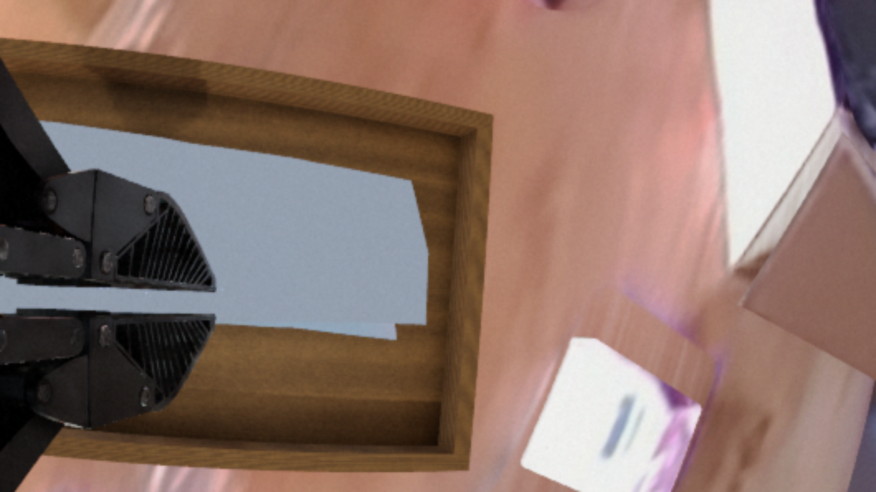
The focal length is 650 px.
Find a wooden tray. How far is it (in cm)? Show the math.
Location: (460, 302)
Edge pixels: (454, 453), (478, 128)
Size in pixels = √((478 − 454)² + (453 − 128)²) = 326 px
Real size ≈ 14.4 cm
Distance = focal length × real size / size in pixels = 650 × 14.4 / 326 = 28.7 cm
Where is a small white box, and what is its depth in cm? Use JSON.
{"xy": [597, 431], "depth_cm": 30.9}
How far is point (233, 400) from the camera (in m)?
0.26
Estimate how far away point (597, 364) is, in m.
0.31
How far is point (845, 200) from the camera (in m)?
0.39
